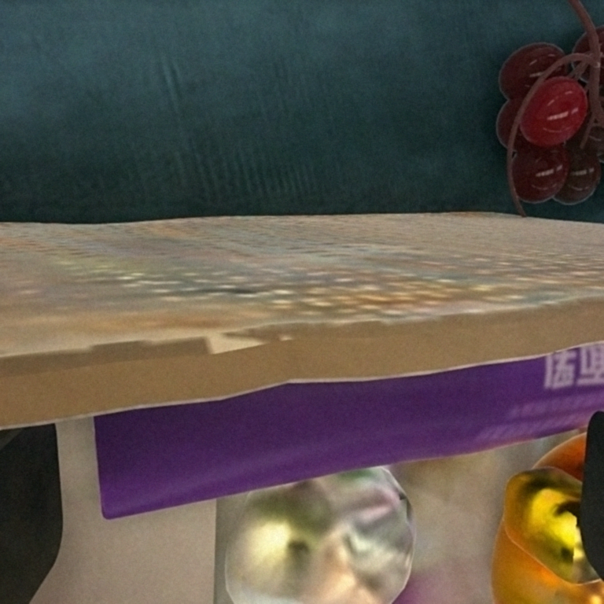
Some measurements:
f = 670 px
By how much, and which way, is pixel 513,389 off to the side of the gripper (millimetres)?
Estimate: 35 mm right.

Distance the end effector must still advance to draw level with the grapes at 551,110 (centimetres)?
11.1 cm in the pointing direction.

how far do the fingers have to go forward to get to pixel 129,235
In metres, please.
About 0.033 m, forward only.

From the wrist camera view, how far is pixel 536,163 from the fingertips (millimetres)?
Distance is 151 mm.

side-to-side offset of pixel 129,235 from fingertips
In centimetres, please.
About 3.4 cm left, I think.

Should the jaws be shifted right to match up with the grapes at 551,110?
yep

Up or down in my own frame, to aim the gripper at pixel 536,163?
It's up.

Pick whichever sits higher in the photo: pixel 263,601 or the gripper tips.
In the photo, the gripper tips appear higher than pixel 263,601.

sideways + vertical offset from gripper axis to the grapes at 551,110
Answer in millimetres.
Move 69 mm right and 59 mm up.

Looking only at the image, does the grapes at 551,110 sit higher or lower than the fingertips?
In the image, the grapes at 551,110 appears higher than the fingertips.

